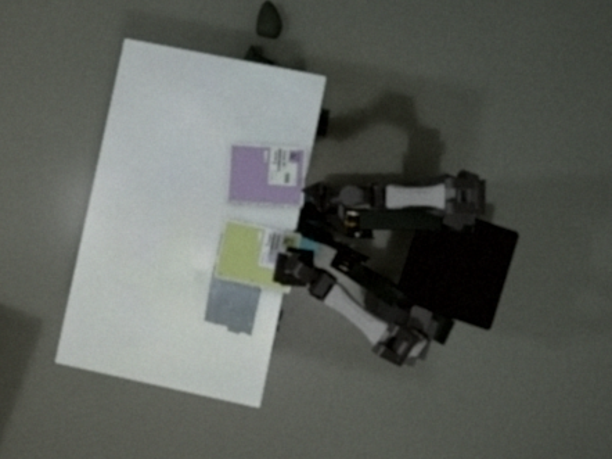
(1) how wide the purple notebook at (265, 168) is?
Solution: Somewhere near 0.26 m.
